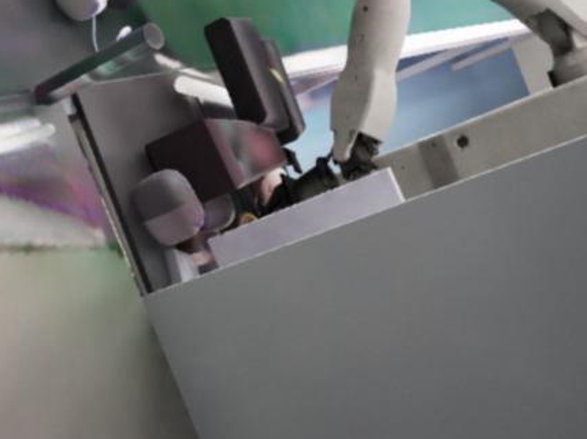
distance camera to point (x=523, y=302) = 1.34 m
closer to viewer point (x=190, y=126) vs point (x=465, y=182) = point (x=465, y=182)
estimated 3D distance, point (x=121, y=92) to the black box at (x=240, y=49) = 0.22 m
